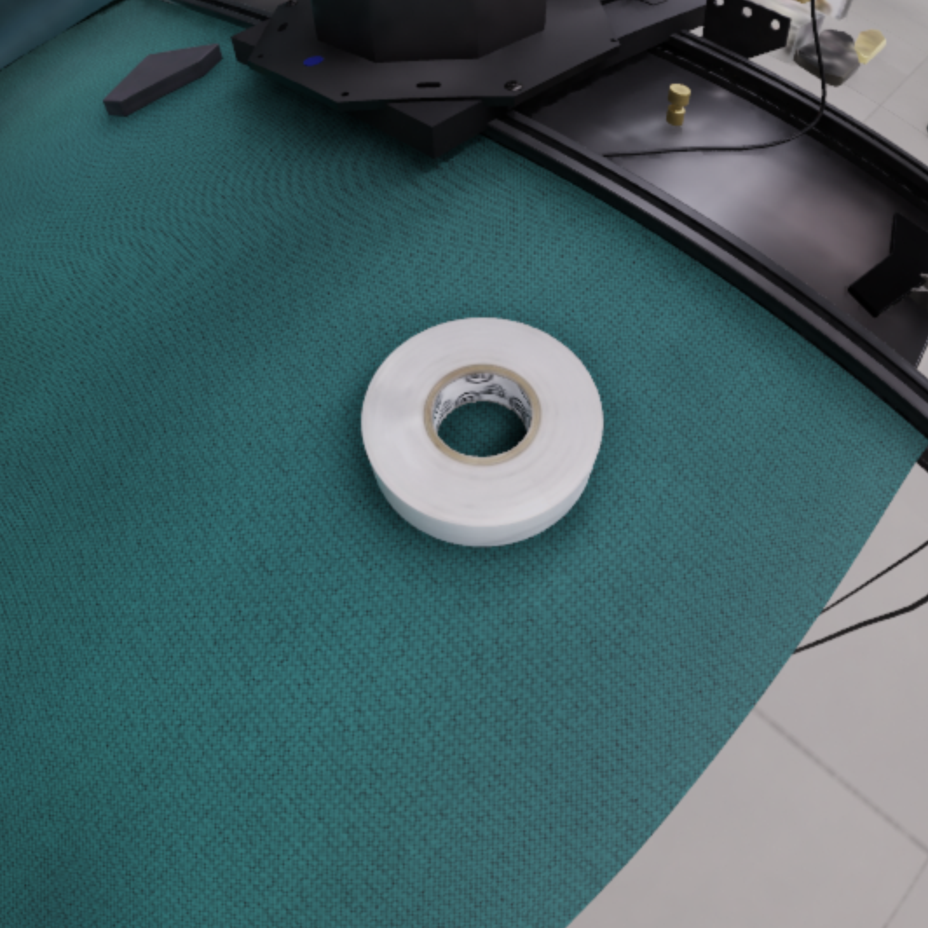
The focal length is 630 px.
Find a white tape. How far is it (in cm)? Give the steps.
Position in the image: (421, 379)
Edges: (361, 431), (601, 431)
Size in the image = 601 - 361 = 240 px
Actual size ≈ 7.5 cm
Distance from the camera = focal length * actual size / size in the image = 630 * 7.5 / 240 = 19.7 cm
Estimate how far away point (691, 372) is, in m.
0.228
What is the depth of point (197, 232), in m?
0.261
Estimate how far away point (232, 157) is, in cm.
28.8
